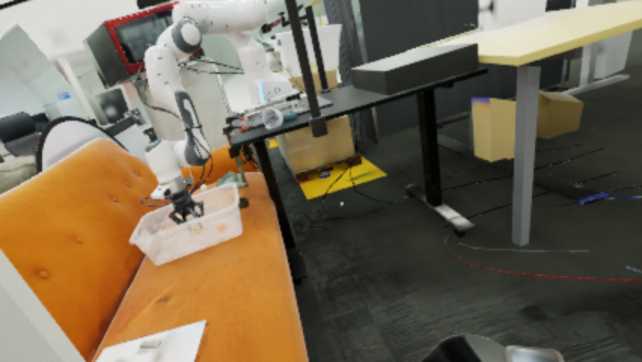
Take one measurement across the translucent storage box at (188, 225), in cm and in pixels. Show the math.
Real span: about 36.8 cm
Edges: (137, 245), (237, 207)
Apparent span = sqrt((237 - 137)^2 + (245 - 207)^2) = 107 px
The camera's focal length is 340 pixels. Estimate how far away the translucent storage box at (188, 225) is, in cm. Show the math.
Distance = focal length * real span / apparent span = 340 * 36.8 / 107 = 116.9 cm
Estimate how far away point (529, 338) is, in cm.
107.3
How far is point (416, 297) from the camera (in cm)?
135.4
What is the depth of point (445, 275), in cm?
142.1
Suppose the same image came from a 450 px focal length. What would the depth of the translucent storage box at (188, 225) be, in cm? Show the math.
Distance = focal length * real span / apparent span = 450 * 36.8 / 107 = 154.8 cm
